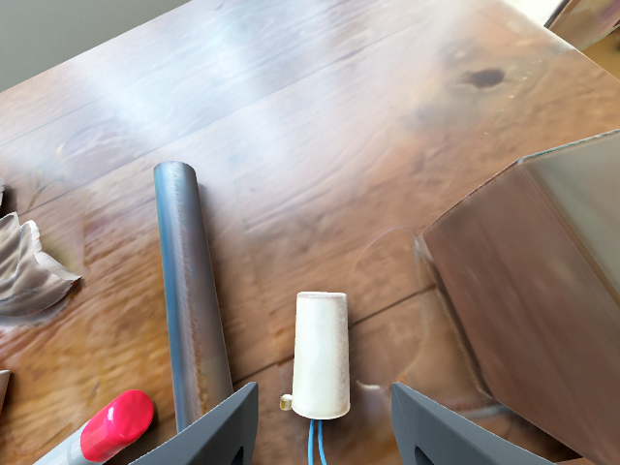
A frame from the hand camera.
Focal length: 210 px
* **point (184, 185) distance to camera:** 13.8 cm
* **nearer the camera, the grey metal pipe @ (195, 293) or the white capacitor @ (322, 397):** The white capacitor
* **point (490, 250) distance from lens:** 7.2 cm
